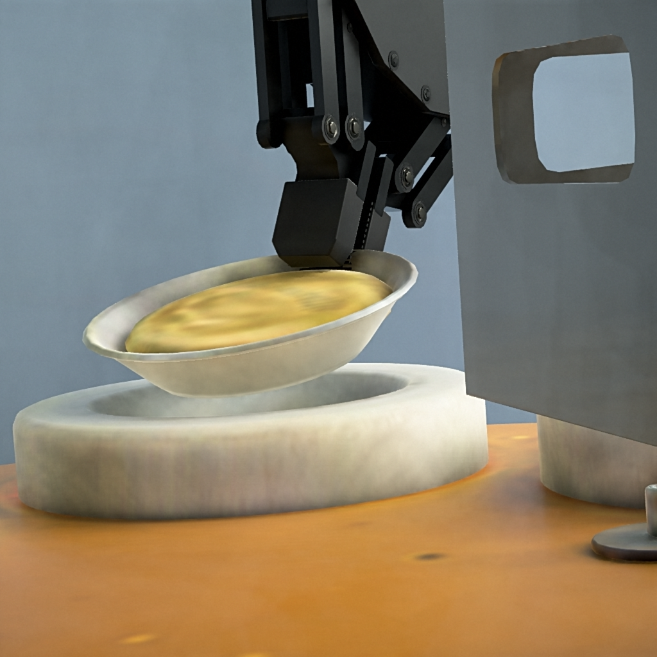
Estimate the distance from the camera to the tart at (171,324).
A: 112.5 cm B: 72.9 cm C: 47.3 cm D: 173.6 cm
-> C
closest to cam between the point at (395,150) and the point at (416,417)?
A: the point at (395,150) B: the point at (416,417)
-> B
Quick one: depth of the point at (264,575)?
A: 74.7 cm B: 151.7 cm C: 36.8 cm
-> C
